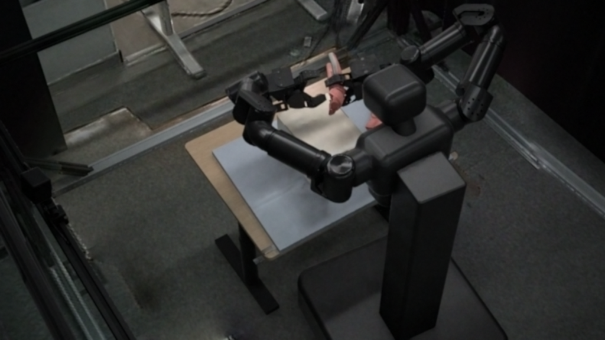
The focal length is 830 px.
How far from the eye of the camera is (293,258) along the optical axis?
3.430 meters

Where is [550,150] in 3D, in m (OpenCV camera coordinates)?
(1.122, -0.090, 3.776)

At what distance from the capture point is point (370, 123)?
2995 millimetres

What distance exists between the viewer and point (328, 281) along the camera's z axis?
3054mm

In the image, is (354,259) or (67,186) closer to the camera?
(354,259)

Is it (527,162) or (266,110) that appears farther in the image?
(527,162)

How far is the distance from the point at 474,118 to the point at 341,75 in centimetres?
47.6

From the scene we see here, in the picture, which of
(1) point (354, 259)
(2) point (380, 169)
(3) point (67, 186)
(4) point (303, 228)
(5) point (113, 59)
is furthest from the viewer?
(5) point (113, 59)

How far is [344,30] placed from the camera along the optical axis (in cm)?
433.5

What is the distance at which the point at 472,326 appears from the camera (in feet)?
9.603

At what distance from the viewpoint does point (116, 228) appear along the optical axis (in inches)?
139.69

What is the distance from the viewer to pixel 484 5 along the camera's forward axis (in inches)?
101.07

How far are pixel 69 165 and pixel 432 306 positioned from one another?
173.8 cm

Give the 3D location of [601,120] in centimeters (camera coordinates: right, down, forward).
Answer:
(120.5, -19.9, 335.9)

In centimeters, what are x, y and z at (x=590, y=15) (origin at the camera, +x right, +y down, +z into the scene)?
(108.7, -58.3, 314.9)

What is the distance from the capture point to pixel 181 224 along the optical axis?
355.6cm

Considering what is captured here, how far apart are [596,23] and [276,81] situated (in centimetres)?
131.1

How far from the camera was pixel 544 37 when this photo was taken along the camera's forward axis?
3424 millimetres

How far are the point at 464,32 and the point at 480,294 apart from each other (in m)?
1.169

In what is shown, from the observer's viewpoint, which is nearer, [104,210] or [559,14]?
[559,14]

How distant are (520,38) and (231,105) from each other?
135.3 cm

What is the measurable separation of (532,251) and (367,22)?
140.6 cm

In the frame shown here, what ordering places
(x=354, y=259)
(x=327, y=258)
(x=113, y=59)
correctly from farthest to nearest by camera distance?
1. (x=113, y=59)
2. (x=327, y=258)
3. (x=354, y=259)
